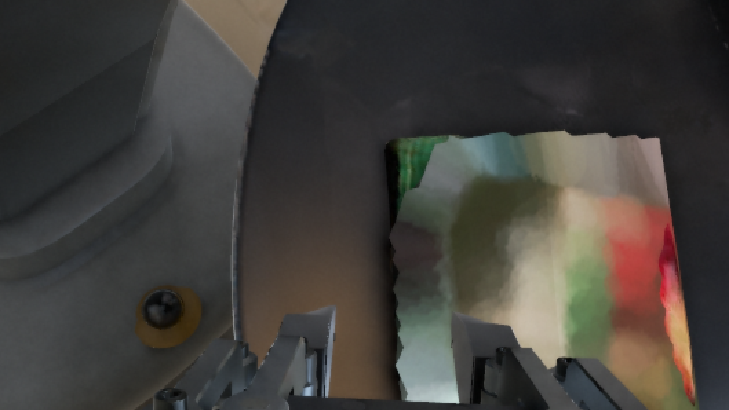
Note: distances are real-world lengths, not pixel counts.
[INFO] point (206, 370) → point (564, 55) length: 12.7 inches.
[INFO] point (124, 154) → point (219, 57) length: 8.6 inches.
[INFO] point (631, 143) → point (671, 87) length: 2.3 inches.
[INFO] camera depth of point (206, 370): 5.4 inches.
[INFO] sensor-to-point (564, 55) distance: 16.1 inches.
